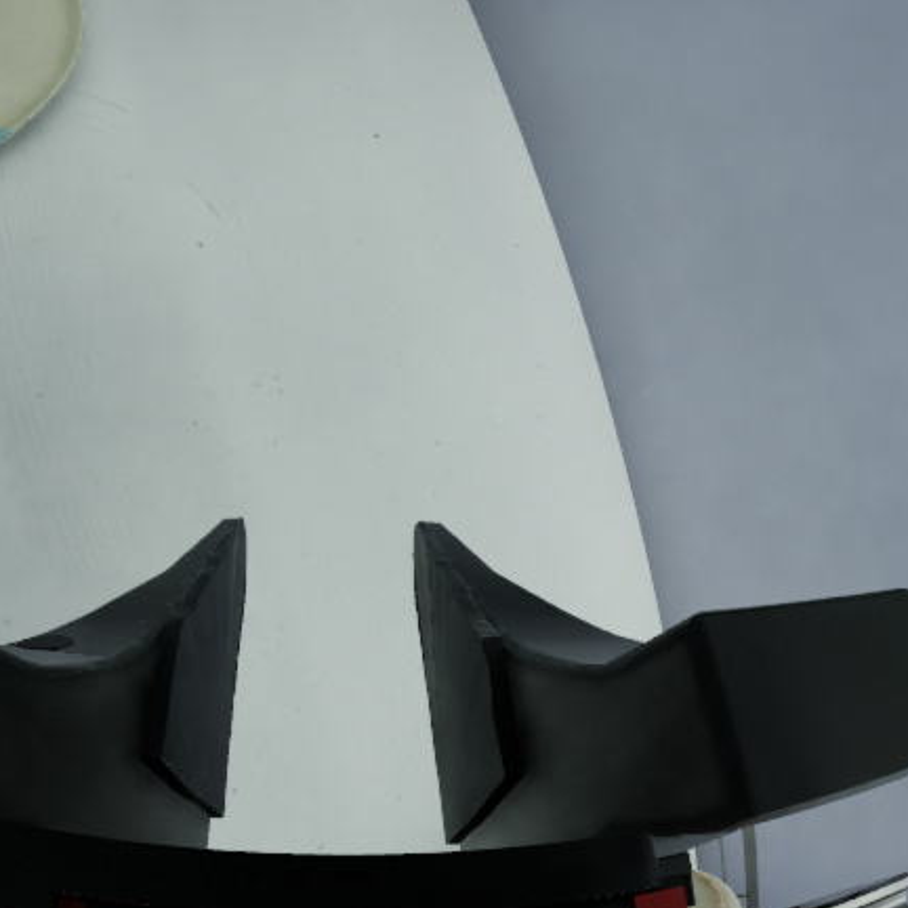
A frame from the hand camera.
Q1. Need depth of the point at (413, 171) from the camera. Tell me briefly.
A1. That's 19.5 in.

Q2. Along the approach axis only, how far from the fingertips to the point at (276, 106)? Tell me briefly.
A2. Something like 14.2 in.

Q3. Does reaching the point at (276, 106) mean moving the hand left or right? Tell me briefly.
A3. Should be left.

